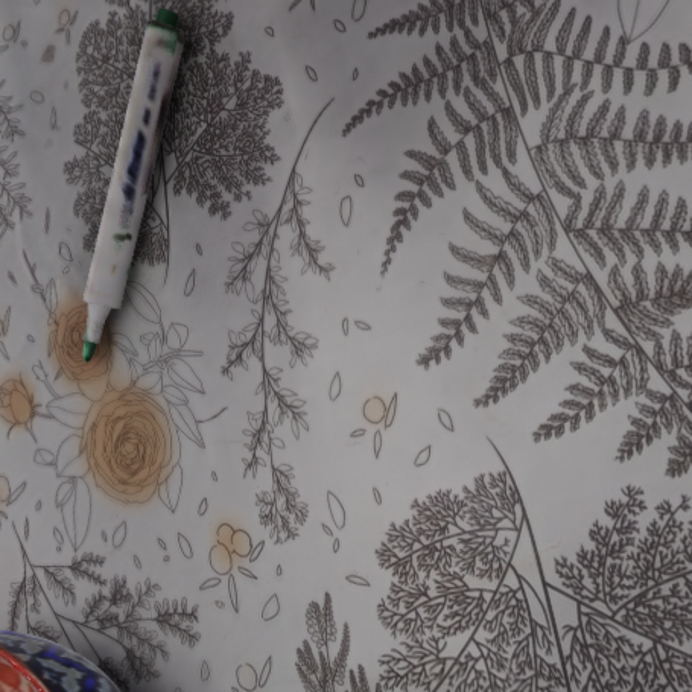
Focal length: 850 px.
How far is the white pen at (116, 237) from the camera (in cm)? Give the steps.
Physical size ≈ 11.7 cm
Endpoints: (87, 361), (170, 10)
Size in the image = √((170 − 87)² + (361 − 10)²) = 361 px
Distance from the camera = focal length × physical size / size in the image = 850 × 11.7 / 361 = 27.5 cm
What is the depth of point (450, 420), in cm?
23.3
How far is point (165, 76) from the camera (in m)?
0.274
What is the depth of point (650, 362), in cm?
20.8
